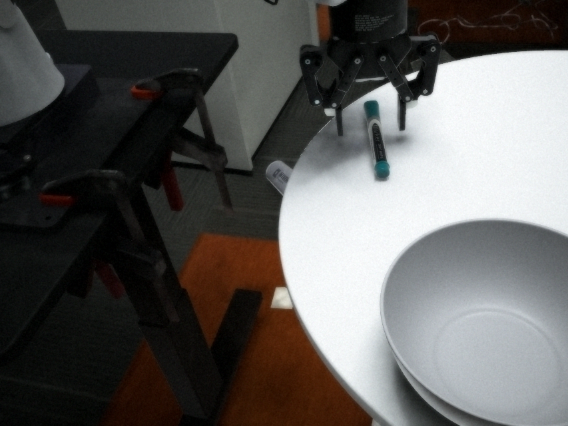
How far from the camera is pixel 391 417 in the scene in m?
0.397

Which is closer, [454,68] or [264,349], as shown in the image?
[454,68]

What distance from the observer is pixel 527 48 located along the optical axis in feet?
7.106

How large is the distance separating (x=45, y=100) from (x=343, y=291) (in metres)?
0.424

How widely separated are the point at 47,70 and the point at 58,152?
0.321 ft

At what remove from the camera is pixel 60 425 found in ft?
4.074

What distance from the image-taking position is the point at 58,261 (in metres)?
0.554

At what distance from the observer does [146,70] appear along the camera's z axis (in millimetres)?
830

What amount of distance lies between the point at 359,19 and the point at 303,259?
0.737ft

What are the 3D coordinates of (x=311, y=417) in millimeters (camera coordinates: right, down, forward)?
(58, 431, 1176)

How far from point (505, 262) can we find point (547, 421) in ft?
0.407

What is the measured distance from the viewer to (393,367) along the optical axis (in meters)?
0.426

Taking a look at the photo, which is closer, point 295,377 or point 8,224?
point 8,224

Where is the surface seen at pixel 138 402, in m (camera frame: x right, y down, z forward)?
(-0.324, 0.424, 1.256)

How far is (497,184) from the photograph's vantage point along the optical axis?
1.838ft

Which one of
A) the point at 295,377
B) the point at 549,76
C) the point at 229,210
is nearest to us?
the point at 549,76

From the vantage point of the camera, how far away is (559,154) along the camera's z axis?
1.905 feet
